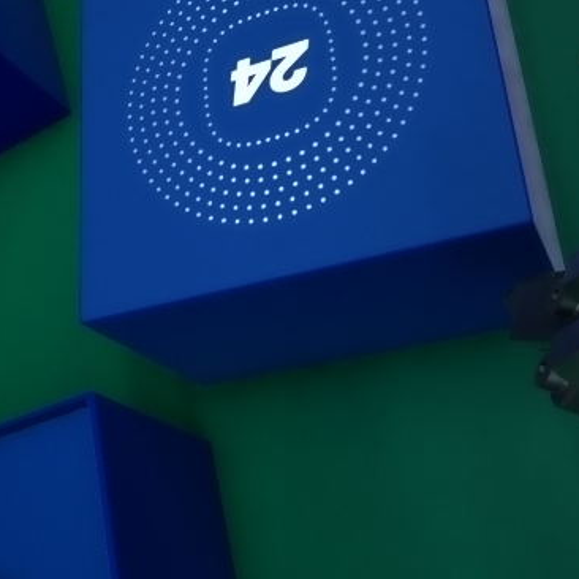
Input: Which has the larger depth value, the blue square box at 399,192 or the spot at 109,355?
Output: The spot at 109,355.
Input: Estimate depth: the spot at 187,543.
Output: Around 29cm.
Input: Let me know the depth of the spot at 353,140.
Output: Around 26cm.
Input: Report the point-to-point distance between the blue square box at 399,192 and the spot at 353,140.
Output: Around 2cm.
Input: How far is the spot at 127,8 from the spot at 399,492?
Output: Around 17cm.
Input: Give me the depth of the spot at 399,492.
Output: Around 30cm.
